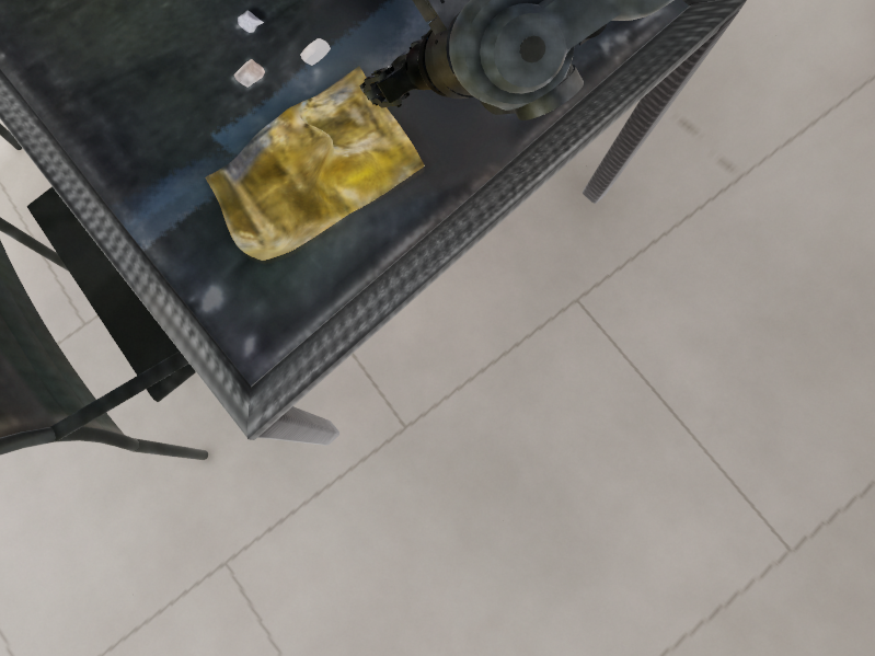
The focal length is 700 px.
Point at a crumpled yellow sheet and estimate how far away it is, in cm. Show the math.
Position in the image: (264, 194)
Opposite edges: (225, 219), (392, 116)
Apparent size = sqrt((392 - 225)**2 + (219 - 116)**2) = 196 px
Physical size ~ 24.5 cm
Distance = focal length * physical size / apparent size = 700 * 24.5 / 196 = 87.5 cm
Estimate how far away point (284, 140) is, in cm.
86.9
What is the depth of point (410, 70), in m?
0.693
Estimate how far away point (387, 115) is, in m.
0.880
